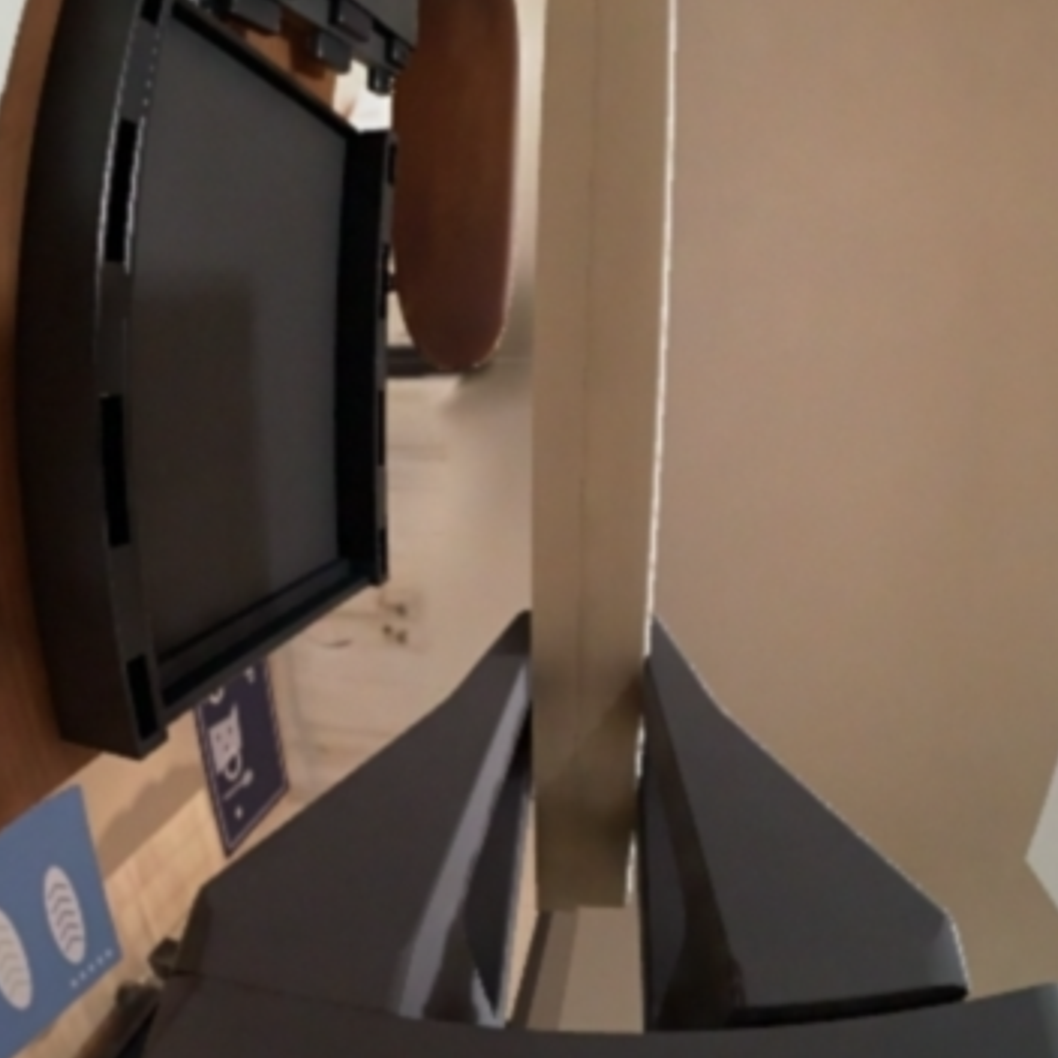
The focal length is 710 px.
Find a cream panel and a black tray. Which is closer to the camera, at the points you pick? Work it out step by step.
Cream panel: at (611, 208), depth ≈ 7.8 cm
Black tray: at (232, 238), depth ≈ 35.2 cm
Depths: 7.8 < 35.2
Answer: cream panel
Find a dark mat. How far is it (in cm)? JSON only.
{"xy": [247, 788], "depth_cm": 164.2}
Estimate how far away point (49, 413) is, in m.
0.232
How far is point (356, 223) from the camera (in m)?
0.496
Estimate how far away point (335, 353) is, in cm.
51.9
